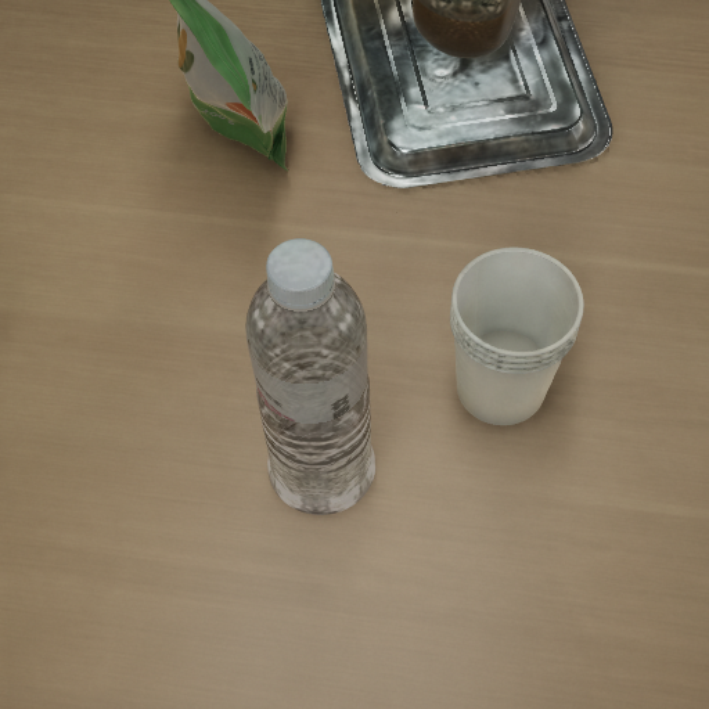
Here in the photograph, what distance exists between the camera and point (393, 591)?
2.316 feet

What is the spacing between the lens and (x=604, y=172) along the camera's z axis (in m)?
0.868

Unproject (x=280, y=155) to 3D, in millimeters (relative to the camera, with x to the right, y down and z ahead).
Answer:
(-52, -140, 857)

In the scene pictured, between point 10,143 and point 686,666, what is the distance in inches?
23.06

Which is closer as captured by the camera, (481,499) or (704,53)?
(481,499)

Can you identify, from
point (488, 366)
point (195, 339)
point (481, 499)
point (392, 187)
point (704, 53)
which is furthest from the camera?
point (704, 53)

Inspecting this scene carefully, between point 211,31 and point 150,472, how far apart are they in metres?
0.269

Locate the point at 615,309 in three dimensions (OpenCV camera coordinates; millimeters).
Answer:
(173, -30, 806)

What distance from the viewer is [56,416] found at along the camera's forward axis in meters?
0.771

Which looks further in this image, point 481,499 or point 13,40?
point 13,40

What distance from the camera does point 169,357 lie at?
79.2 centimetres

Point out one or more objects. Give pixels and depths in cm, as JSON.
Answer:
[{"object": "clear bottle", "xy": [331, 467], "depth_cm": 67.8}, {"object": "green white pouch", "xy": [215, 46], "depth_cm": 72.5}]

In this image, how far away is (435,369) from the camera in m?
0.784

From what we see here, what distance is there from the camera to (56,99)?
0.913m

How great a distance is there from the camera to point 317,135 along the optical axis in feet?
2.921

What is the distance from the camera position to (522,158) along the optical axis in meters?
0.872

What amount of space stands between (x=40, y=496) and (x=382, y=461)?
0.209 metres

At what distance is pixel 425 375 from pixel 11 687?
0.310 m
